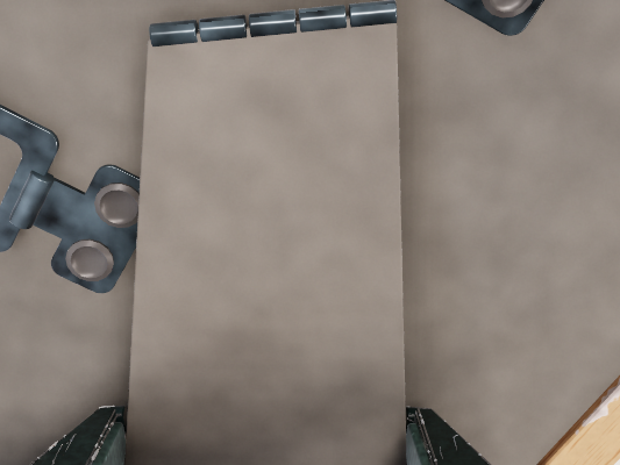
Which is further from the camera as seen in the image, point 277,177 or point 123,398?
point 123,398

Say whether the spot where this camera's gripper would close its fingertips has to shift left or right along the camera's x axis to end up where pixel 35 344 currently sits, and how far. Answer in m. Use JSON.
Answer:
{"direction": "left", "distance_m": 0.032}

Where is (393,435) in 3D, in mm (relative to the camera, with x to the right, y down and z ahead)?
(11, 28, 113)

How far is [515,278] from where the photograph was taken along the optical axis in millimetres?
110

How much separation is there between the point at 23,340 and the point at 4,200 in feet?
0.072

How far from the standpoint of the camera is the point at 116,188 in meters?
0.101

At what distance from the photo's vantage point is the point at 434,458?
0.328 ft

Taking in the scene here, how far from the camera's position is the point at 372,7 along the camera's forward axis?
90 mm

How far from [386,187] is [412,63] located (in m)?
0.015

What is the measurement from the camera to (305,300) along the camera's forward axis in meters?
0.104

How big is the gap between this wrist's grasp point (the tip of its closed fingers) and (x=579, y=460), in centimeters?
4.8

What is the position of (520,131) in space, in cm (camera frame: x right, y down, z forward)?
(2.6, -1.2, 10.0)

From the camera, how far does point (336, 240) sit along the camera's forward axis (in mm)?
101

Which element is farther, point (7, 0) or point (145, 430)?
point (145, 430)

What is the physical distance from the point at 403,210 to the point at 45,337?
0.052 meters

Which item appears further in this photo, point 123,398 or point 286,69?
point 123,398

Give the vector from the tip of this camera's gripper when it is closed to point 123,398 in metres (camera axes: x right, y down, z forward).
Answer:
(-0.021, -0.002, 0.002)

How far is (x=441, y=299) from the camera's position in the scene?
0.111 metres

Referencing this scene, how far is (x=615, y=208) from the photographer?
10.5 centimetres

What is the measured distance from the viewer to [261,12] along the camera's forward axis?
9.2 cm

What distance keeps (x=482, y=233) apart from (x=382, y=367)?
22 mm

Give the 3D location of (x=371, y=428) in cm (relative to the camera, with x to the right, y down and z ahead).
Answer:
(0.8, 2.7, 11.2)

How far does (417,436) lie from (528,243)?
0.029 meters
